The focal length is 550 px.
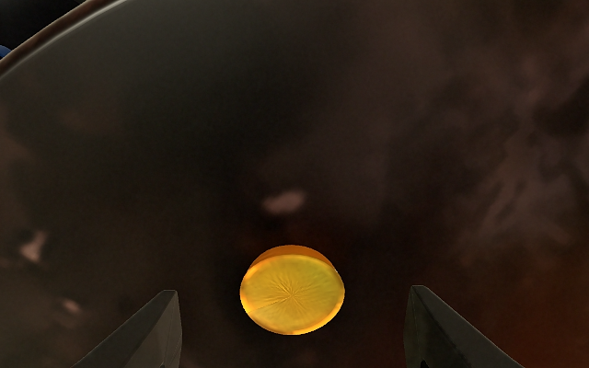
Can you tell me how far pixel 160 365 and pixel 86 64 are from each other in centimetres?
5.8

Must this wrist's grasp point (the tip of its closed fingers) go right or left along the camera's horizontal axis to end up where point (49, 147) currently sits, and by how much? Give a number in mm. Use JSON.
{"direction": "left", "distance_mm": 51}

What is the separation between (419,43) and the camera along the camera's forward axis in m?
0.103

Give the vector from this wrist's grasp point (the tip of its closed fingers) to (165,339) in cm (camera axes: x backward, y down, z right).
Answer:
(1.3, 0.2, -2.4)

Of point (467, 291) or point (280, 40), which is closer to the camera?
point (280, 40)

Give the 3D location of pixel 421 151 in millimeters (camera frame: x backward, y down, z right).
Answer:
(-114, -7, 27)

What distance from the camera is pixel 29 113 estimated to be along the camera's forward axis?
110 millimetres

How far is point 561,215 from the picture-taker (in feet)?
0.400

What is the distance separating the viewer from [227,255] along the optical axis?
128 mm

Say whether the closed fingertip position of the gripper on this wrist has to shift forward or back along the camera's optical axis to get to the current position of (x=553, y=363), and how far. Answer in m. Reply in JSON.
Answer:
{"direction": "forward", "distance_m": 0.031}

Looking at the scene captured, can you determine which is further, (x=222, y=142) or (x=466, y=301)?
(x=466, y=301)

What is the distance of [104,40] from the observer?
0.337 feet

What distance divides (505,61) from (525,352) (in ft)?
0.265

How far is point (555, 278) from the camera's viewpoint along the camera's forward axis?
0.131 meters

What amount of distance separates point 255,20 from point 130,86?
0.028 metres

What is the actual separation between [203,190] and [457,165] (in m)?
0.055

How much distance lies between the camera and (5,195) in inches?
4.72

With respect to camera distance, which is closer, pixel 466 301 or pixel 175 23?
pixel 175 23

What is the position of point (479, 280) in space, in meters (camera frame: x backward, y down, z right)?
(-0.131, 0.023, 0.044)

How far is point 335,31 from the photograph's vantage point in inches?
4.00

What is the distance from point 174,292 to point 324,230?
0.036 metres

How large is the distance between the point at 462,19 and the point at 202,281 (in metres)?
0.081

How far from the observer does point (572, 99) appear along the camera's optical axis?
0.108m

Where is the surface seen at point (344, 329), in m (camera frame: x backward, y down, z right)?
(-0.139, 0.037, 0.013)

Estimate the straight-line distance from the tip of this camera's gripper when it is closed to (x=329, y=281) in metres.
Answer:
0.011
